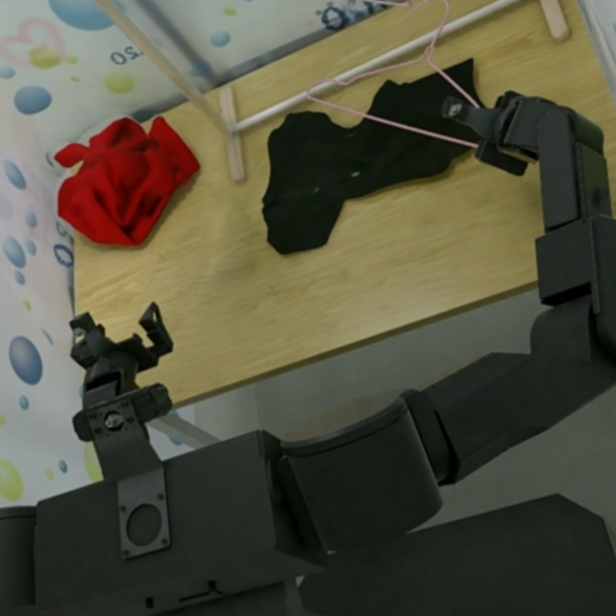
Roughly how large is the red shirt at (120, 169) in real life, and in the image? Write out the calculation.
Real size ≈ 26.5 cm
Opposite edges: (75, 229), (162, 116)
Size in the image = √((162 − 75)² + (229 − 116)²) = 143 px
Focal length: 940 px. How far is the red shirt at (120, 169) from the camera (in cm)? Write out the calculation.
Depth = focal length × real size / size in the image = 940 × 26.5 / 143 = 174.2 cm
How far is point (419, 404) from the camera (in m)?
0.865
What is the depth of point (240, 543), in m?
0.830
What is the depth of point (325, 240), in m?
1.531
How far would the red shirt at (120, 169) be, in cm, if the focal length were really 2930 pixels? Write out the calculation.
Depth = focal length × real size / size in the image = 2930 × 26.5 / 143 = 543.0 cm
